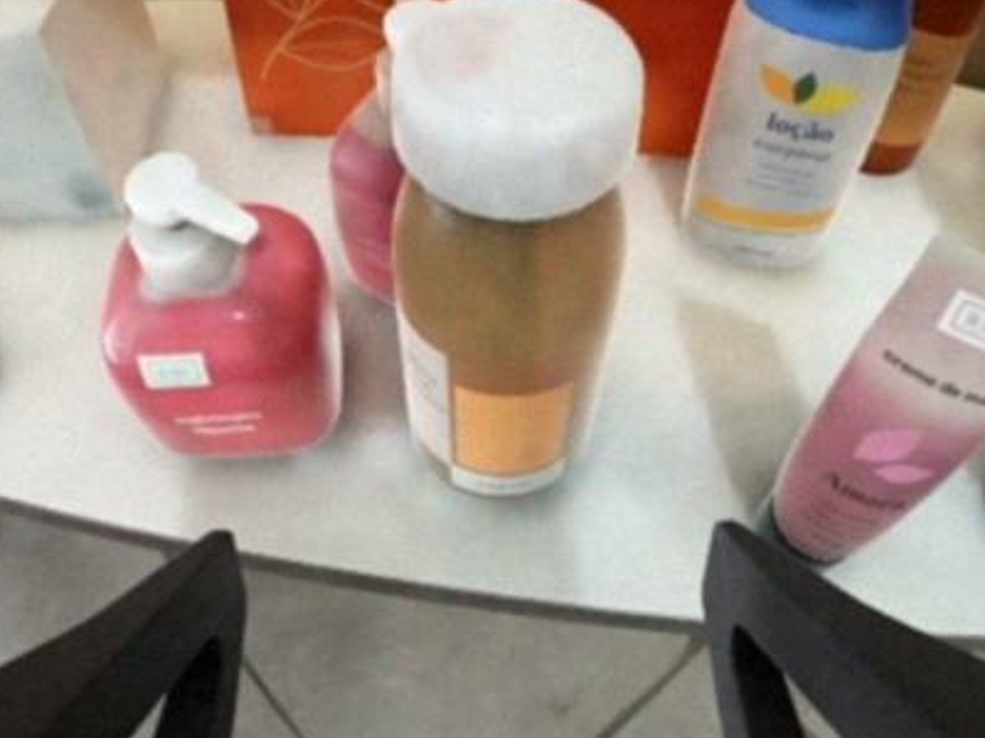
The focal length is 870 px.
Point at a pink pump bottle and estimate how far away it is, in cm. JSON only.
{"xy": [200, 353], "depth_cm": 23.3}
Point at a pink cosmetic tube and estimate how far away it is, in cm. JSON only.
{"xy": [964, 360], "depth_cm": 16.5}
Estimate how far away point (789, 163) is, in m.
0.275
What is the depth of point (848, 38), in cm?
22.8
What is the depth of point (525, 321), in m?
0.191
